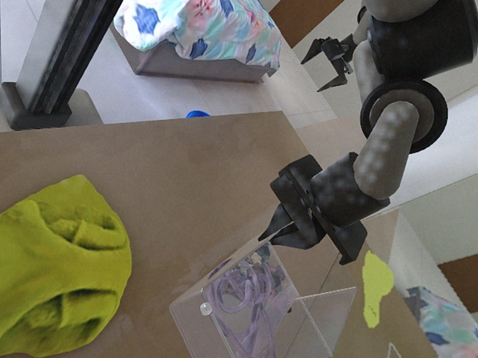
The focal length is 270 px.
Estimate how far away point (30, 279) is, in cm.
21.3
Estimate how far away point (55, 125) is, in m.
0.94
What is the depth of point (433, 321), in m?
0.29
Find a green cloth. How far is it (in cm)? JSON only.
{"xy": [25, 297], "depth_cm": 20.4}
